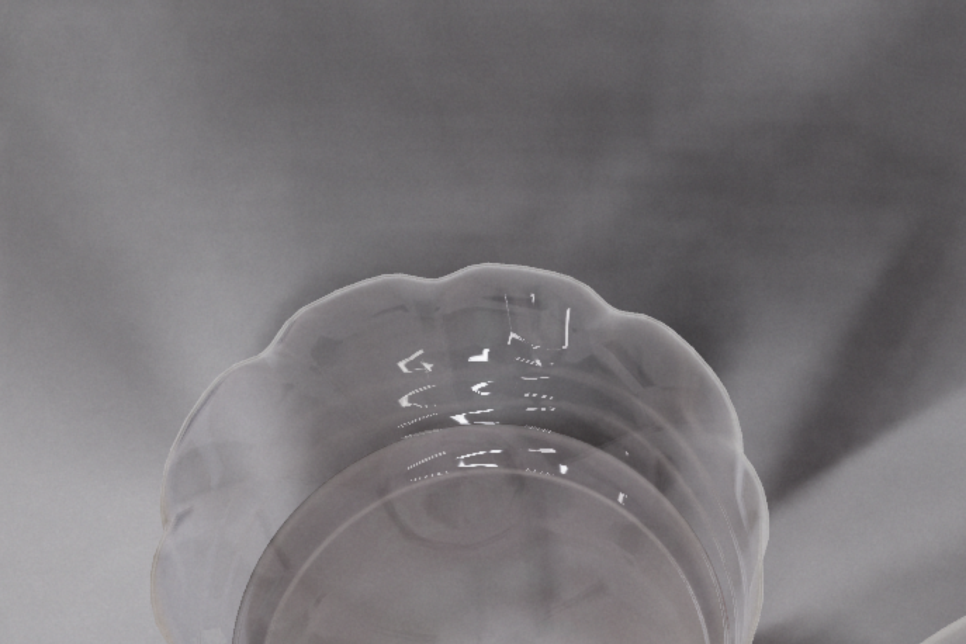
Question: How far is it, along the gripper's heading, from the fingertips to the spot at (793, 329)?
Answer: 14 millimetres or so.

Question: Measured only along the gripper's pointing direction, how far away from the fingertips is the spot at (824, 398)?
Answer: 17 millimetres along the approach axis.

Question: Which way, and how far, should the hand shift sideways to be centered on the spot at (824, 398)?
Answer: 48 millimetres right, more or less.

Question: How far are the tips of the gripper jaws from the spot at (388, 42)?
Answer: Close to 88 millimetres.

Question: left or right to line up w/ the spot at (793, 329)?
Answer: I'd say right.

